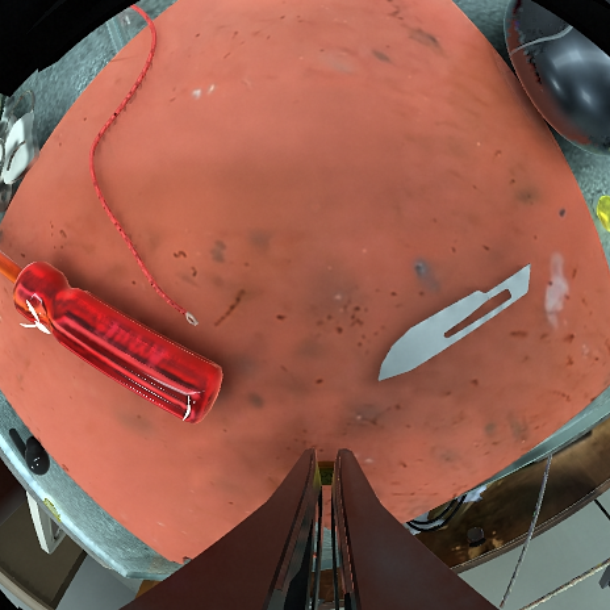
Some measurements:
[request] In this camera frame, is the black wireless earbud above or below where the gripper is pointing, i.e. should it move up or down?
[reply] Down
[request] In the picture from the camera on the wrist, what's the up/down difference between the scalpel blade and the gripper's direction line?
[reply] Up by 3.5 cm
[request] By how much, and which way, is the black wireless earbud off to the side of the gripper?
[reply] Left by 16.3 cm
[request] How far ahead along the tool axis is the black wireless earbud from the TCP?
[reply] 0.8 cm
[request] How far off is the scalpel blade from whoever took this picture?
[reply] 9.4 cm
